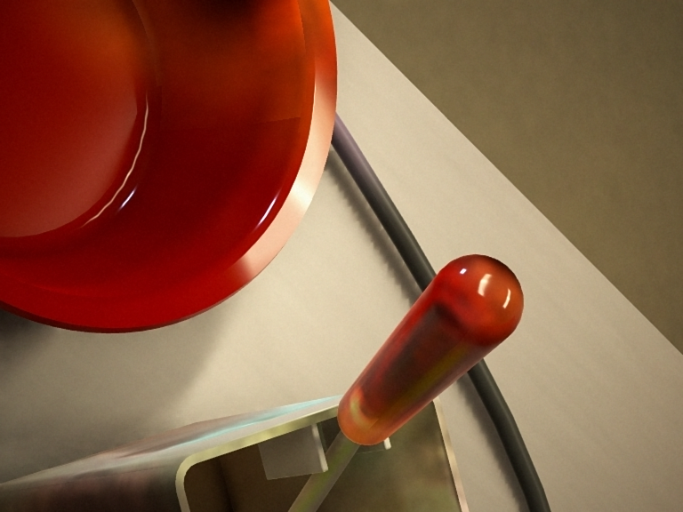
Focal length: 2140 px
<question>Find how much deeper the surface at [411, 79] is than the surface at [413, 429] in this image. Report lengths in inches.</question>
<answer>54.4</answer>
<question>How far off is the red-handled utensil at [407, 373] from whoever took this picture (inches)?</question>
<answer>17.9</answer>
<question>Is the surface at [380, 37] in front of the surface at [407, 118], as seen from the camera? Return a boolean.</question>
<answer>False</answer>
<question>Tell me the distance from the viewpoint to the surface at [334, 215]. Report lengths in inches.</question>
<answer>25.7</answer>
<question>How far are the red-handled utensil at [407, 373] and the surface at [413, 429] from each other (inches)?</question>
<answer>3.4</answer>
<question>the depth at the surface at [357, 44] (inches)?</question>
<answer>26.4</answer>
